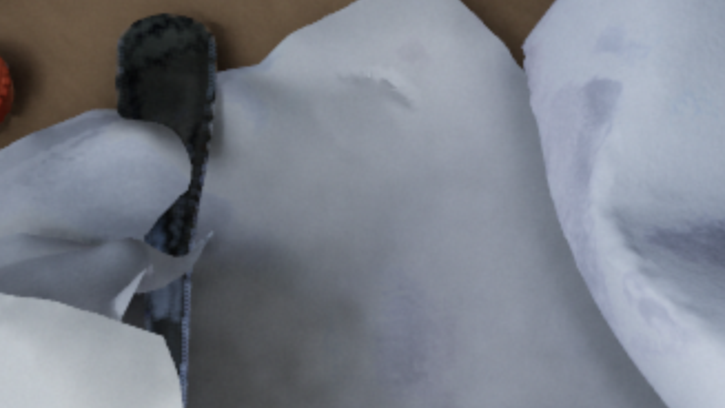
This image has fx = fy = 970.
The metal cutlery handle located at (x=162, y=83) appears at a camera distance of 241 millimeters.
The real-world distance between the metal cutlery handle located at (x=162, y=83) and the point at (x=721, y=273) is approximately 136 millimeters.
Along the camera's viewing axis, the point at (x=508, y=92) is 261 millimeters out.
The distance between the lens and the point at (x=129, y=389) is 143 millimeters.
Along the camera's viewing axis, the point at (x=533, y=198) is 241 millimeters out.
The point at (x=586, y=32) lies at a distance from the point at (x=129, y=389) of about 135 millimeters.
